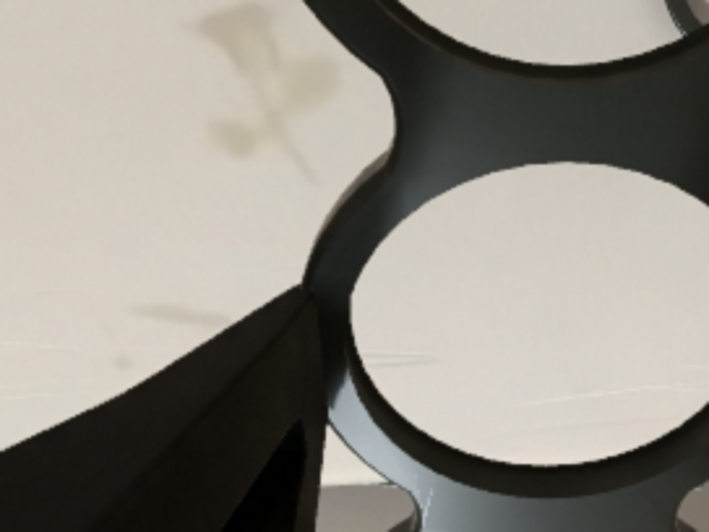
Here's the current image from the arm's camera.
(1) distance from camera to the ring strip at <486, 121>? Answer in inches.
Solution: 3 in
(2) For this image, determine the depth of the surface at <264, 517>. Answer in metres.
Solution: 0.08 m
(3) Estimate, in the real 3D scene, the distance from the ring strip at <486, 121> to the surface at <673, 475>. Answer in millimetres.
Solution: 50 mm
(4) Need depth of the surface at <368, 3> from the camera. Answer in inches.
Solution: 3 in
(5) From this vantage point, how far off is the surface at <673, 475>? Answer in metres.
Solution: 0.10 m
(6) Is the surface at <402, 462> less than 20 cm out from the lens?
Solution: yes
